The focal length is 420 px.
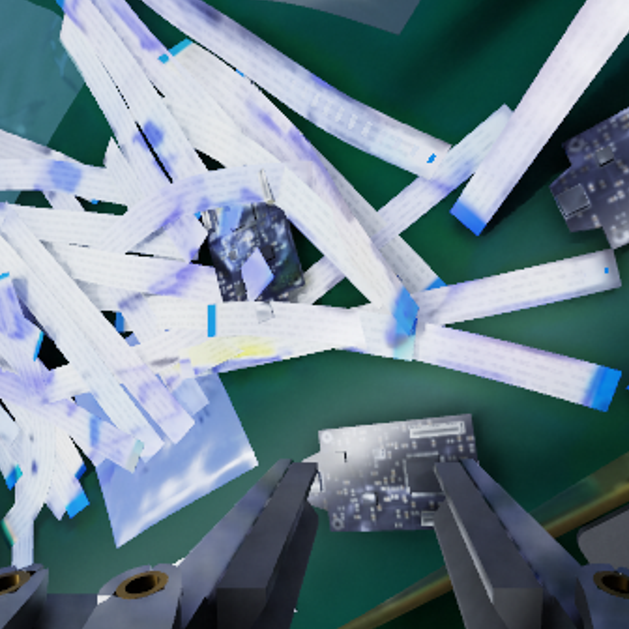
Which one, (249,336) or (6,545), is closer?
(249,336)

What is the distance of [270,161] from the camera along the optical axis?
0.20 m

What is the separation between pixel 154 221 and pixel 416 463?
16.3 cm

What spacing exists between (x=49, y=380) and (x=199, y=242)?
12.0cm

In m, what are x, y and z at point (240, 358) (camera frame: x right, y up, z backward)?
(-0.030, -0.023, -0.193)

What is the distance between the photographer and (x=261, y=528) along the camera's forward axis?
0.258 feet

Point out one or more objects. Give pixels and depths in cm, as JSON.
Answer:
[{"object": "white strip", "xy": [541, 369], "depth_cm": 13.8}, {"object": "flat strip", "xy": [498, 298], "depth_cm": 15.0}]

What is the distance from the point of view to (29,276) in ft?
0.83

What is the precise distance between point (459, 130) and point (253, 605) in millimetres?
173

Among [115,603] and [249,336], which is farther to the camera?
[249,336]

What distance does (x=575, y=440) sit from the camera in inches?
5.14

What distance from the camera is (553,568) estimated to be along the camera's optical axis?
56mm

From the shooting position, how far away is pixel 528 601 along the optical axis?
5.3 centimetres

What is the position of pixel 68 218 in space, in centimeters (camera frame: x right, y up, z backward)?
(-12.3, 4.4, -24.9)

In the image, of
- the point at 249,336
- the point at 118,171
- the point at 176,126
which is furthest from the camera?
the point at 118,171

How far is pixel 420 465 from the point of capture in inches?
5.67

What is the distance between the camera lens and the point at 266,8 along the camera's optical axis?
0.734 ft

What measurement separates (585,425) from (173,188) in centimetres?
19.9
